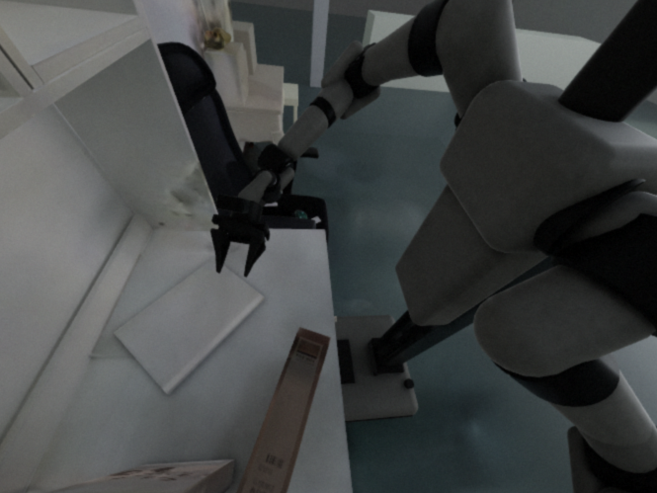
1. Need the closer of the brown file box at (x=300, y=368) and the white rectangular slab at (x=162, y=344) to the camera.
the brown file box
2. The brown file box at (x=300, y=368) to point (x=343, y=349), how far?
approximately 33.6 inches
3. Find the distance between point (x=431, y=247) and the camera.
approximately 17.5 inches
